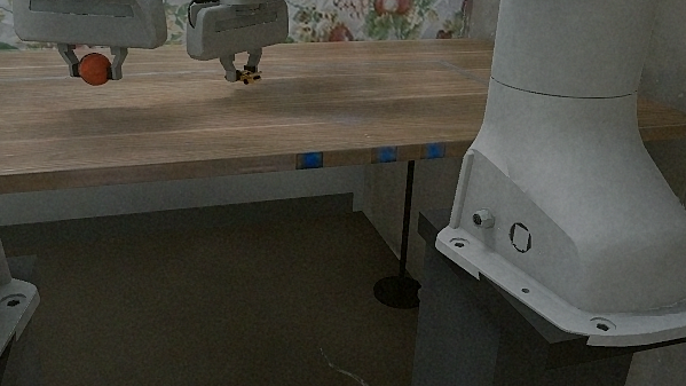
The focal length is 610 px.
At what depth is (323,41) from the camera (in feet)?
4.915

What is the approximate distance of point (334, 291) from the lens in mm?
2029

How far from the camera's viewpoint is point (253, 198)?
2435 millimetres

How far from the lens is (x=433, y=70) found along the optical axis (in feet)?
4.007

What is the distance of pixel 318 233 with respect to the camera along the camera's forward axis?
2.406 m

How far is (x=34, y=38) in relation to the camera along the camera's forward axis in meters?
0.792

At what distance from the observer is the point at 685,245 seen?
42.9cm

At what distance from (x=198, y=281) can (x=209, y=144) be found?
136.2 centimetres

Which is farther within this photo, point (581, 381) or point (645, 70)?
point (645, 70)

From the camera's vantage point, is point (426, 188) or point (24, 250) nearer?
point (426, 188)

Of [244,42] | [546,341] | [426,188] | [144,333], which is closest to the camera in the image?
[546,341]

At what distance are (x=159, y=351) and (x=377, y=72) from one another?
1043 mm

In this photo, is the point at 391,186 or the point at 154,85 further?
the point at 391,186

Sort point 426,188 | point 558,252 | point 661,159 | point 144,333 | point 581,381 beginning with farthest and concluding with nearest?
point 426,188, point 144,333, point 661,159, point 581,381, point 558,252

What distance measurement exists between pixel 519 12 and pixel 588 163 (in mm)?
119

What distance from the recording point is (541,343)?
1.335ft

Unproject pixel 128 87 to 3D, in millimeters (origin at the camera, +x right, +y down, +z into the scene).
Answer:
(-366, -180, 1032)

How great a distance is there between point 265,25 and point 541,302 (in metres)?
0.703

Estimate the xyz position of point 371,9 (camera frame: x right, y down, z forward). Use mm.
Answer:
(70, -448, 1497)

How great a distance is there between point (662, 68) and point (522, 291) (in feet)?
2.464

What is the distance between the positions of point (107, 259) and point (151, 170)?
62.68 inches

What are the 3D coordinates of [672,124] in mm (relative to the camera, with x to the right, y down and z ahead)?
(494, -103, 931)

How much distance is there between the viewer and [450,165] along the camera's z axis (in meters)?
1.786
